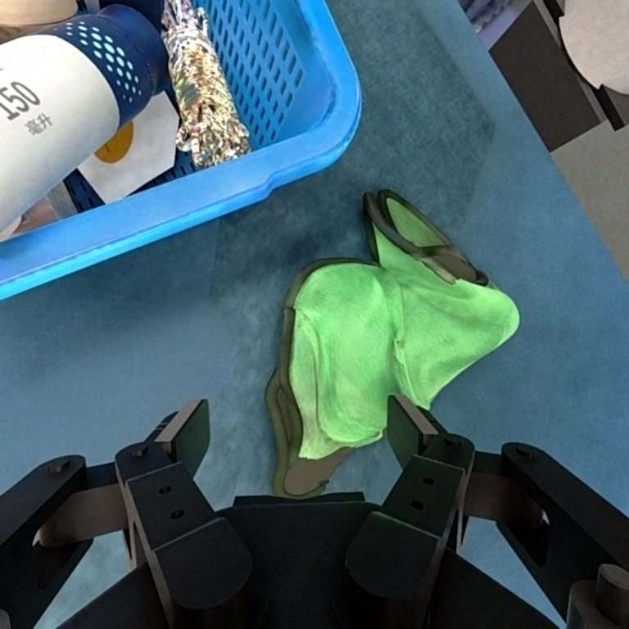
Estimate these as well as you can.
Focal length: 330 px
I'm wondering how far pixel (244,91) is from the blue basket near (183,205). [cm] Number only. 14.3
I'm wondering how far pixel (480,158) is from pixel (298,164). [cm] Number only. 23.0
I'm wondering how far the green cloth near (335,319) is from pixel (520,345). [cm] Number only. 19.3
I'm wondering how far pixel (36,140) is from pixel (350,331). [cm] Number only. 18.5
What's the depth to the green cloth near (335,319) in cm? Number only. 23.0
At what distance from the camera does the blue basket near (183,205) appear in cm? Number only. 14.8
Camera distance of pixel (520,345) in cm? Number only. 30.7
